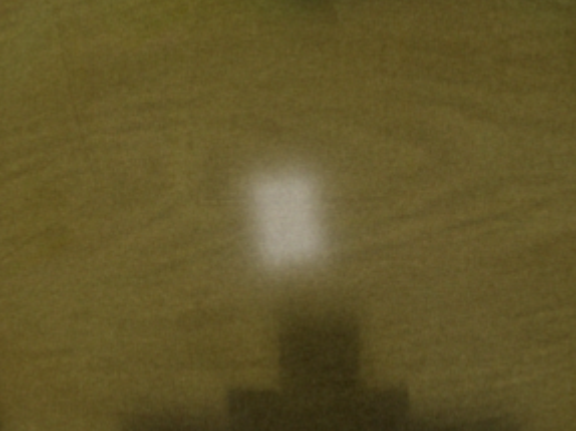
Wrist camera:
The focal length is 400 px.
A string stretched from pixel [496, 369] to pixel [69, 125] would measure 18.4 cm.
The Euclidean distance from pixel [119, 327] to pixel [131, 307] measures 0.9 cm.
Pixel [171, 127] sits 13.3 cm from the camera.
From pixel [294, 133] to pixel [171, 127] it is 4.3 cm.
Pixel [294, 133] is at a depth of 13.0 cm.
